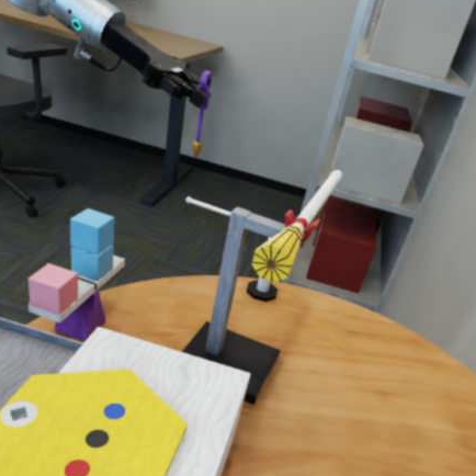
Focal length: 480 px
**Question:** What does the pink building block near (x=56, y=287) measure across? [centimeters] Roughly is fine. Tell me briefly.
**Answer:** 5 cm, roughly.

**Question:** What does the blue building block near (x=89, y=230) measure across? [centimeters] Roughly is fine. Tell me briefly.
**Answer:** About 4 cm across.

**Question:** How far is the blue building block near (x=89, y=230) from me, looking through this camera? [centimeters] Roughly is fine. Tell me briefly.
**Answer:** Around 46 cm.

